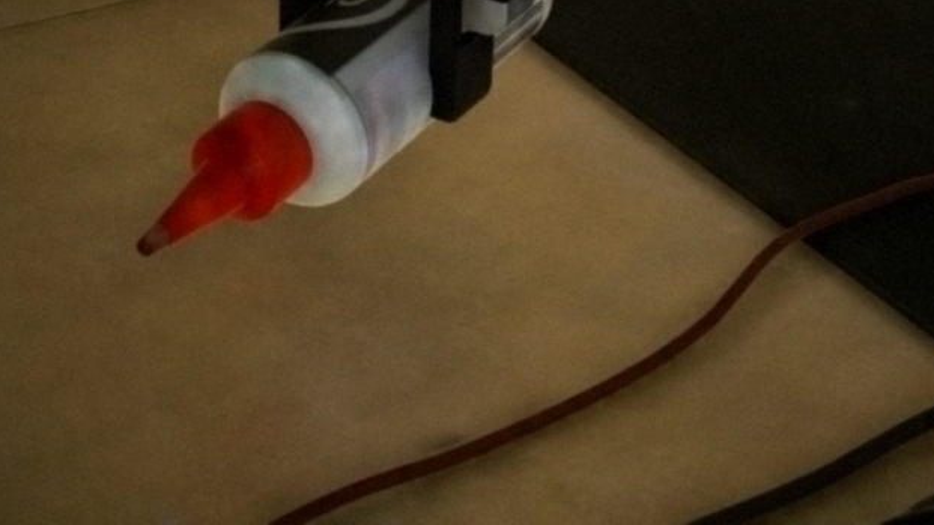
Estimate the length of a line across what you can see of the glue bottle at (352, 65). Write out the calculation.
True span ≈ 4.1 cm
Opposite edges: (311, 9), (408, 142)
Span in the image = sqrt((408 - 311)^2 + (142 - 9)^2) = 165 px
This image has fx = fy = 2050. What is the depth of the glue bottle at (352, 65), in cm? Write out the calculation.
Depth = focal length * true span / span in the image = 2050 * 4.1 / 165 = 50.9 cm
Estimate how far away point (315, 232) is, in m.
0.528
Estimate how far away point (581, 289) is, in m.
0.512
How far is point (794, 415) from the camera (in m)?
0.471
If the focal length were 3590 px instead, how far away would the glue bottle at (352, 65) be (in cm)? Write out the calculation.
Depth = focal length * true span / span in the image = 3590 * 4.1 / 165 = 89.2 cm
